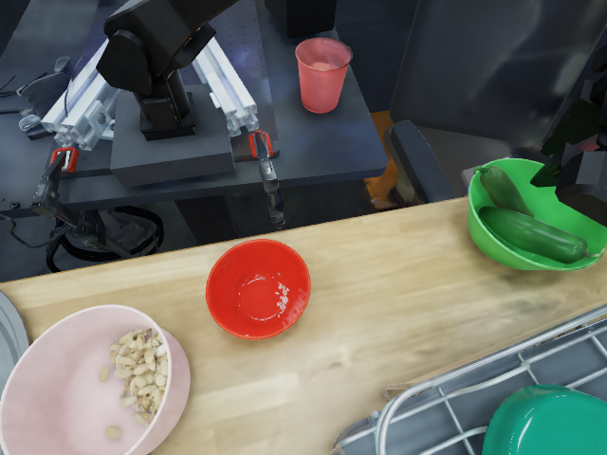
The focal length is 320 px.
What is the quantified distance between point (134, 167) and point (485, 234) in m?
0.42

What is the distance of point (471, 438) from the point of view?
0.962 ft

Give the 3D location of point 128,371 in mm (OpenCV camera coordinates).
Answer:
(-176, 145, 322)

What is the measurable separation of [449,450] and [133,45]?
461 millimetres

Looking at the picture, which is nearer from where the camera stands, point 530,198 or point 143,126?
point 143,126

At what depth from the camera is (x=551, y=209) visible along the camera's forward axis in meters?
0.43

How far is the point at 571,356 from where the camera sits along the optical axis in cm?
32.5

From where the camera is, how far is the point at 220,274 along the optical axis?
0.35 m

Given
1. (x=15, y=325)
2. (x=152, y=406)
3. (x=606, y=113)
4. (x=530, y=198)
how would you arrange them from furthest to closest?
(x=530, y=198) → (x=15, y=325) → (x=152, y=406) → (x=606, y=113)

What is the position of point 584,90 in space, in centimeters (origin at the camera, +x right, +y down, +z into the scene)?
(27.1, -13.2, 30.8)

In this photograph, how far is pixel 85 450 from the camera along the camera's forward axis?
11.41 inches

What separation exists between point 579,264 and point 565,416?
17.4cm

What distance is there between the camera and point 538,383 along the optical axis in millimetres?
300

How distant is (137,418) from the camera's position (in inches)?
12.19

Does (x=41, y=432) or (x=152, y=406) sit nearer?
(x=41, y=432)

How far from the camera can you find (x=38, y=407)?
0.27 meters

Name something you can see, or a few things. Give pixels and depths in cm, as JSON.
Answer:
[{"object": "pink container", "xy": [57, 413], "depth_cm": 29.4}, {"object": "red cup", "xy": [323, 96], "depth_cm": 47.3}, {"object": "coiled cable", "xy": [158, 222], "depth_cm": 55.0}, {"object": "red bowl", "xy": [250, 299], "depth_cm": 37.8}]

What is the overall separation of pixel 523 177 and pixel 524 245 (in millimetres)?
103
